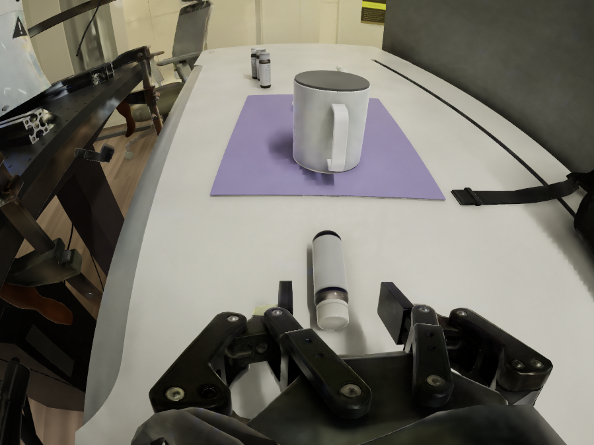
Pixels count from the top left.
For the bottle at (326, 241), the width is 2.3 cm.
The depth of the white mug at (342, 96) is 25.9 cm.
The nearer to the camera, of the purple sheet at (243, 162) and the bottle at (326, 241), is the bottle.
